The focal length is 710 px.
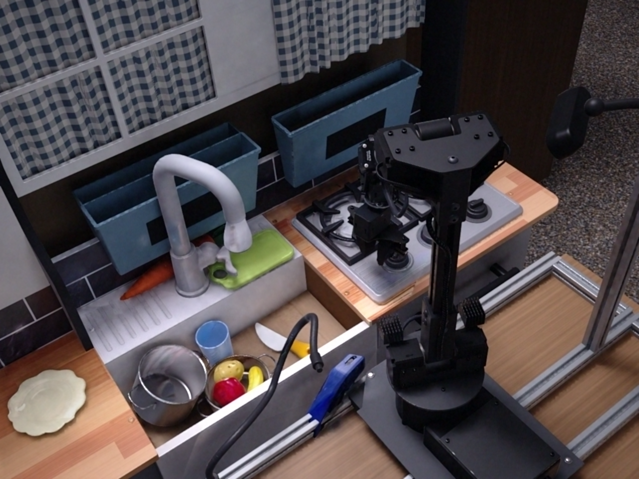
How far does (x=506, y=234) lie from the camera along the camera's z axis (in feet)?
3.497

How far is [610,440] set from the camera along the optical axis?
0.824m

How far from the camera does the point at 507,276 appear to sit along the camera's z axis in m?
1.083

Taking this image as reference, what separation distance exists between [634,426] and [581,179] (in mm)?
1207

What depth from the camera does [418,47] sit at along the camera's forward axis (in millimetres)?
1342

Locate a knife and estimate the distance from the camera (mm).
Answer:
(267,335), 1062 mm

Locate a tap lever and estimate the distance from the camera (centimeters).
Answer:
(210, 258), 100.0 centimeters

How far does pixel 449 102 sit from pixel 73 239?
61.8 centimetres

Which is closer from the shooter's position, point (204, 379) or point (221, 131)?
point (204, 379)

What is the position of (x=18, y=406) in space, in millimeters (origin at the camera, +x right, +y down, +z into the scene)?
(-380, 211, 896)

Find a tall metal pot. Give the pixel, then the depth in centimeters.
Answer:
(158, 401), 91.6 centimeters

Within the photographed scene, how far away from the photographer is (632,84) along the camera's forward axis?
2227 millimetres

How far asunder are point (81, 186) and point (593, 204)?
1.363m

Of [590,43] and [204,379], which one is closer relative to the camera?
[204,379]

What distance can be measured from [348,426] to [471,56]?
2.912 feet

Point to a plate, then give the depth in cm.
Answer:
[44, 397], 90.8 cm

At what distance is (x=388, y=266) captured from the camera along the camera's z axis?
1.014 meters

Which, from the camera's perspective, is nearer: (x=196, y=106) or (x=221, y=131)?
(x=196, y=106)

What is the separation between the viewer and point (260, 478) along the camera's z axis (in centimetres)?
81.7

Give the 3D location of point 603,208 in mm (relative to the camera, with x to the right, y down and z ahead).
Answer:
(739, -81, 1846)

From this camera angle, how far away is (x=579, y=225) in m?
1.808

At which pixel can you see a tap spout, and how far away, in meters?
(188, 165), 0.836 meters
